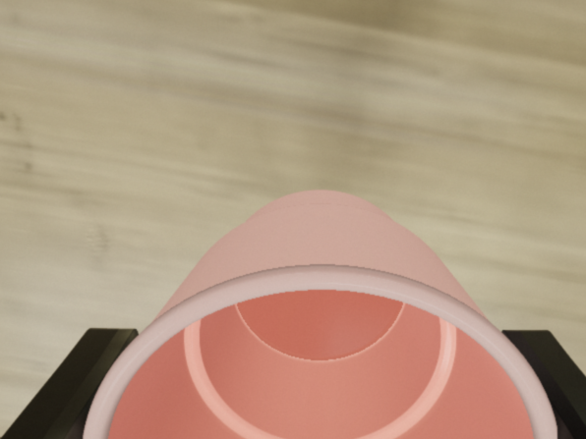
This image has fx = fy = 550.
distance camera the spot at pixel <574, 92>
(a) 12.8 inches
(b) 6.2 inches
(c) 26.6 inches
b
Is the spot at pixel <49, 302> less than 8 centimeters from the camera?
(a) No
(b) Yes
a
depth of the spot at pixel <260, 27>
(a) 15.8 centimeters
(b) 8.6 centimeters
a
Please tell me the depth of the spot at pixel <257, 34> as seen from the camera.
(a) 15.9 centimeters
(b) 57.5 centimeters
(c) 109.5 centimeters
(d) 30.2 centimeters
a
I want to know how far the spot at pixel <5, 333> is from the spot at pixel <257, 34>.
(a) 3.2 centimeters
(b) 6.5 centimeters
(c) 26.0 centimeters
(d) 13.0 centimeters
d
